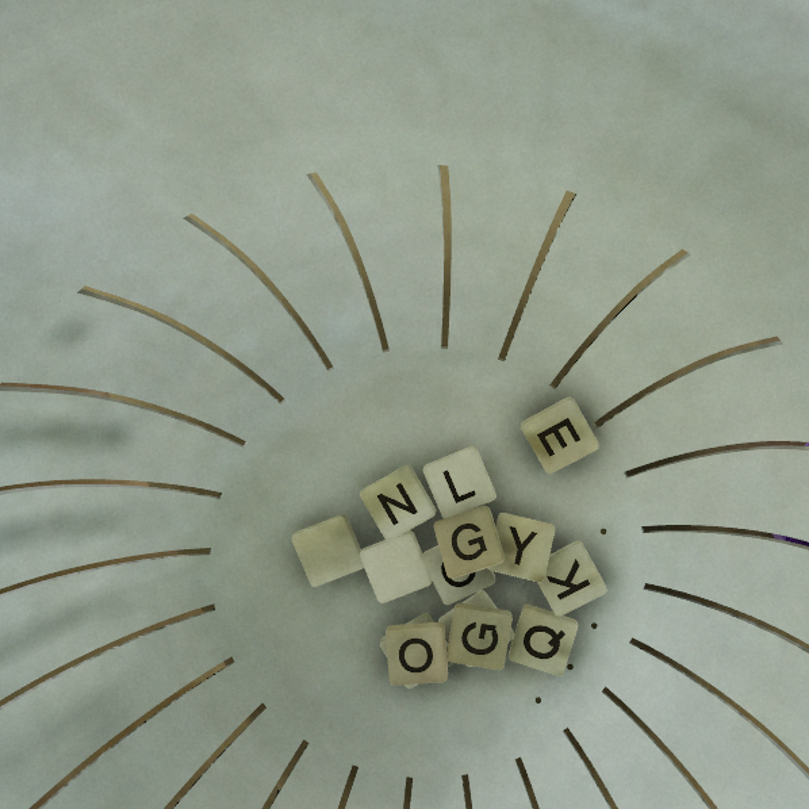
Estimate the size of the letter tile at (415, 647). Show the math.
Real span ~ 2.0 cm
Edges: (414, 623), (418, 684)
Span in the image = sqrt((418 - 414)**2 + (684 - 623)**2) = 61 px
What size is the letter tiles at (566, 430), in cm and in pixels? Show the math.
Real span ~ 1.9 cm
Edges: (533, 450), (586, 420)
Span in the image = sqrt((586 - 533)**2 + (450 - 420)**2) = 61 px
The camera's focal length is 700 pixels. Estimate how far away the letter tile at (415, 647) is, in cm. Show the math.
Depth = focal length * real span / span in the image = 700 * 2.0 / 61 = 23.0 cm
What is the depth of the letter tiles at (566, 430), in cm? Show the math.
Depth = focal length * real span / span in the image = 700 * 1.9 / 61 = 21.8 cm
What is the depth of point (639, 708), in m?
0.224
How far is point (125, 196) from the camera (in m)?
0.130
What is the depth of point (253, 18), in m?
0.095
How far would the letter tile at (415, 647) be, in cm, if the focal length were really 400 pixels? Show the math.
Depth = focal length * real span / span in the image = 400 * 2.0 / 61 = 13.1 cm
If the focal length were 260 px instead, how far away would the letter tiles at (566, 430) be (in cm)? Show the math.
Depth = focal length * real span / span in the image = 260 * 1.9 / 61 = 8.1 cm
